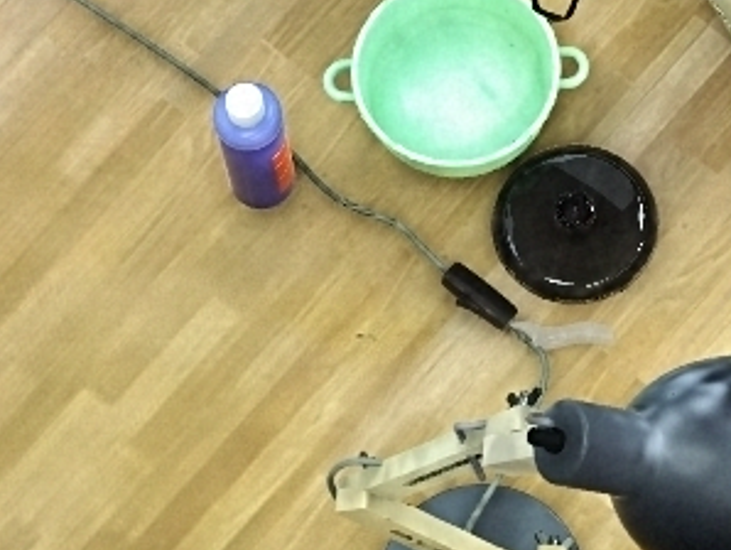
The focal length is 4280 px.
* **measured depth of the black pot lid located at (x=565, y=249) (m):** 3.1
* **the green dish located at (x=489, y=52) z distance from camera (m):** 3.2
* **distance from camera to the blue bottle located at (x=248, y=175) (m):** 3.1
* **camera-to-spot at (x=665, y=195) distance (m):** 3.2
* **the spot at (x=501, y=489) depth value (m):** 3.1
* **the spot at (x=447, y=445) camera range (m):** 2.7
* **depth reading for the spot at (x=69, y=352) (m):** 3.2
